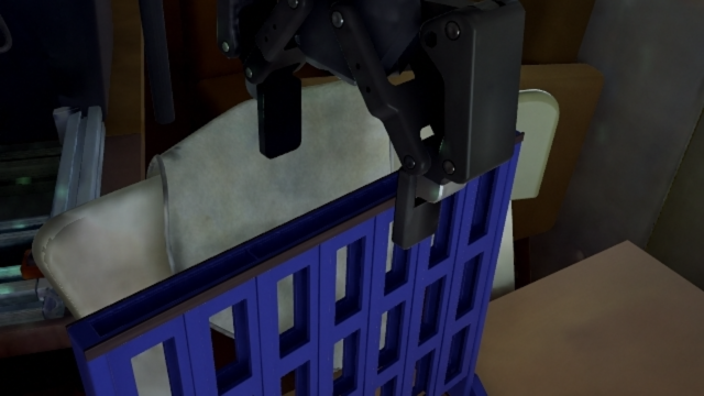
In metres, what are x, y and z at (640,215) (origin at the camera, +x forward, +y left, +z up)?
(1.416, -0.603, -0.036)

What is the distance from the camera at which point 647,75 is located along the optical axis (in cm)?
133.8

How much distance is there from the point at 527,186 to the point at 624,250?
0.166 metres

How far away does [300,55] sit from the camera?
30.2 centimetres

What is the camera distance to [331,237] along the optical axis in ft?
1.005

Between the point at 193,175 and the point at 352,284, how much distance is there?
0.162 meters

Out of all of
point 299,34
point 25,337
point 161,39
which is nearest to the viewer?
point 299,34

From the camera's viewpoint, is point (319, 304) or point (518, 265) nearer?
point (319, 304)

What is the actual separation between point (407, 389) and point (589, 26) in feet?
3.942

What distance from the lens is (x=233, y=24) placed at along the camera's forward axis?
0.305 m

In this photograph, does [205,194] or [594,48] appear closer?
[205,194]

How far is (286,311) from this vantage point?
1.670ft

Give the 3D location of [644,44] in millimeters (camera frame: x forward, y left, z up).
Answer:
(1331, -573, 301)

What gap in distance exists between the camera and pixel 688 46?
1255mm

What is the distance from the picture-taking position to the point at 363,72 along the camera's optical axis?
0.795ft

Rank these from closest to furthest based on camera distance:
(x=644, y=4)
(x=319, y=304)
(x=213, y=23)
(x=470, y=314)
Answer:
(x=319, y=304), (x=470, y=314), (x=644, y=4), (x=213, y=23)

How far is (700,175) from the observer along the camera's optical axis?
136.7 centimetres

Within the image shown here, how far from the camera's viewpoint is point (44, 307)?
0.598m

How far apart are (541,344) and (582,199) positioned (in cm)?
102.7

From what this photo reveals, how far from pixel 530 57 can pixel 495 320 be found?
34.45 inches

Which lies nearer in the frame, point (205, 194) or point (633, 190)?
point (205, 194)

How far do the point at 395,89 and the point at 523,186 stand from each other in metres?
0.389

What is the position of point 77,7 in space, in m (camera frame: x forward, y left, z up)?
(0.780, 0.315, 0.219)
